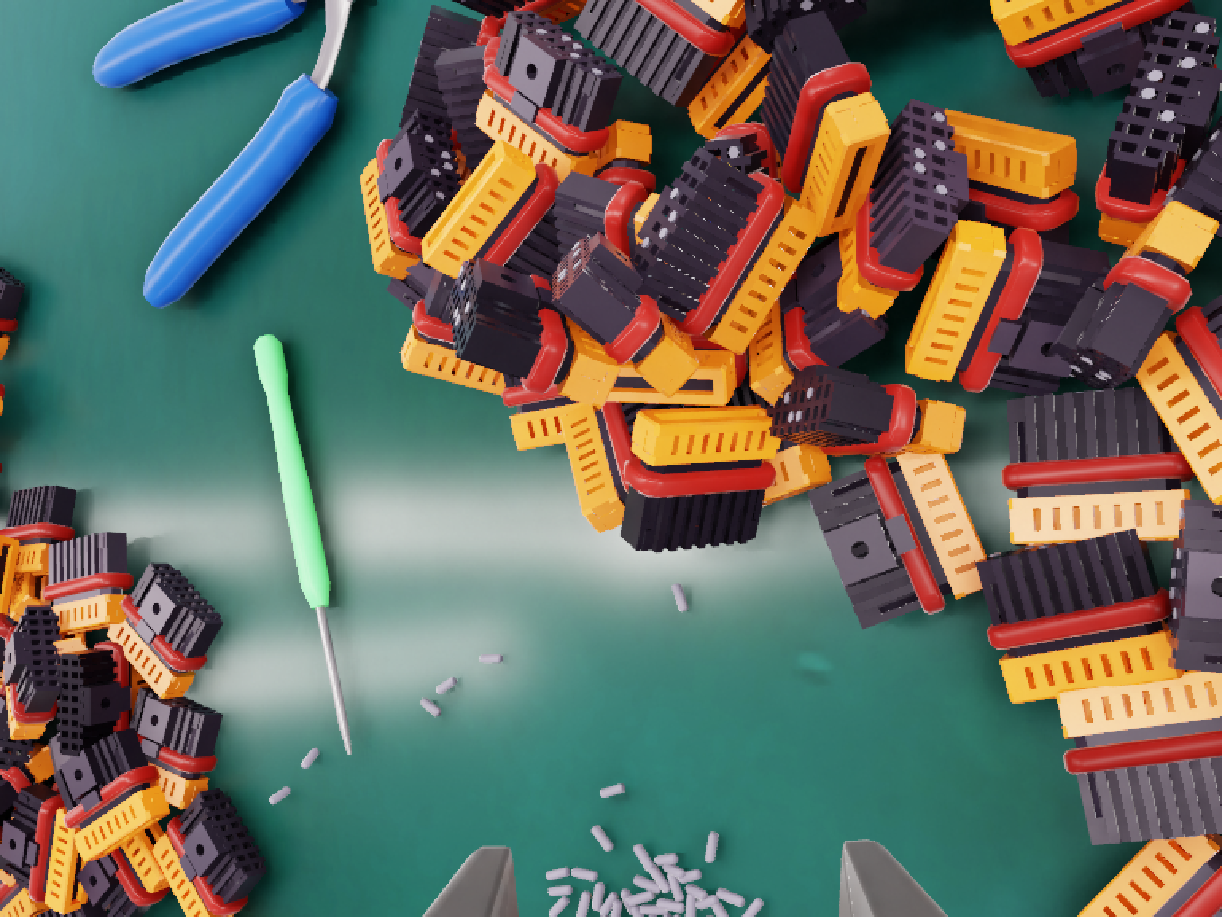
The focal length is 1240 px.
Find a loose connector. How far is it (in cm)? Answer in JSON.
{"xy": [1098, 637], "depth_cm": 24.6}
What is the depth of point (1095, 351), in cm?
22.4
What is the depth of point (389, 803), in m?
0.36
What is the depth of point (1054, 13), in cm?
24.1
